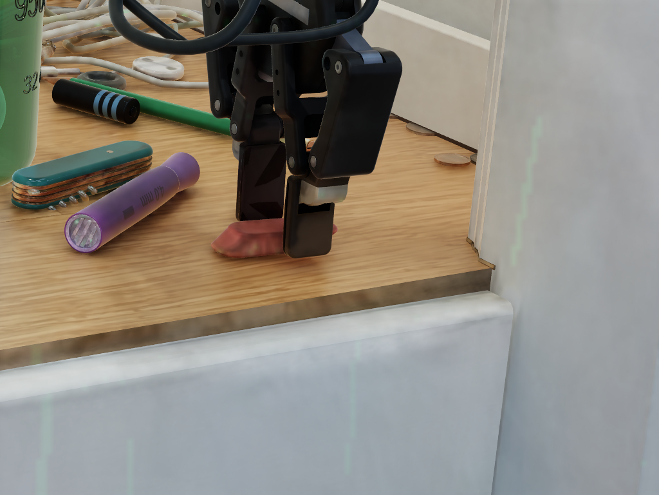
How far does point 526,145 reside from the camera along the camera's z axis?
102.3cm

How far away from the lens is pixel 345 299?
1.00 meters

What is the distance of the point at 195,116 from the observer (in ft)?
4.00

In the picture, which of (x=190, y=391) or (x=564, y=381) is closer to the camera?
(x=190, y=391)

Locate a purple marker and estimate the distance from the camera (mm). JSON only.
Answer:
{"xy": [144, 199], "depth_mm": 1056}

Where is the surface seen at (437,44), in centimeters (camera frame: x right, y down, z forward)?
(5.8, -10.9, 124.1)

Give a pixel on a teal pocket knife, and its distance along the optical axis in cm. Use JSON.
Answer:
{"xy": [78, 176], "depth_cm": 108.4}

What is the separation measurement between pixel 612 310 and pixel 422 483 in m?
0.12

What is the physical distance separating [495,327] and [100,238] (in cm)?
18.1

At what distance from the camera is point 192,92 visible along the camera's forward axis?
50.77 inches

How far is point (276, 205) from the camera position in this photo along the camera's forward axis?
41.88 inches

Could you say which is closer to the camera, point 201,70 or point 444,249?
point 444,249

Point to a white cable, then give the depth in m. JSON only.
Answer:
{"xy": [74, 28], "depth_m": 1.281}

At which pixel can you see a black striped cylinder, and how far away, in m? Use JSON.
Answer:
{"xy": [114, 104], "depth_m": 1.211}

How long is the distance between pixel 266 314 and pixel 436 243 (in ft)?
0.42

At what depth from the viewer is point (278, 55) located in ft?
3.26

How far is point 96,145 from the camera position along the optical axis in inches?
46.33

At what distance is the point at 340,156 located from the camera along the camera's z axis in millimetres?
980

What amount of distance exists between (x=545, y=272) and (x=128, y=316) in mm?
193

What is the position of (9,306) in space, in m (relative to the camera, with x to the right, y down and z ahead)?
(-0.131, 0.024, 0.950)

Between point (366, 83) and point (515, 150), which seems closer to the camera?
point (366, 83)
